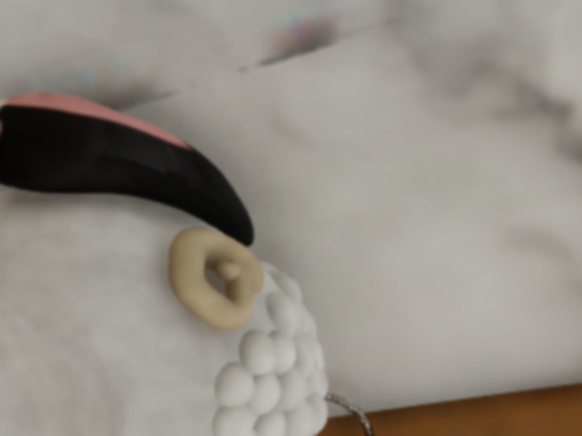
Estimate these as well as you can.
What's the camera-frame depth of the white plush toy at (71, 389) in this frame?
222 millimetres

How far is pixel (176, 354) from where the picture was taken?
223 millimetres

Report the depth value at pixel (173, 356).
222 millimetres

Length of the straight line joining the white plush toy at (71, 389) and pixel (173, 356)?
20 millimetres

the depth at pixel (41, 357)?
222 millimetres

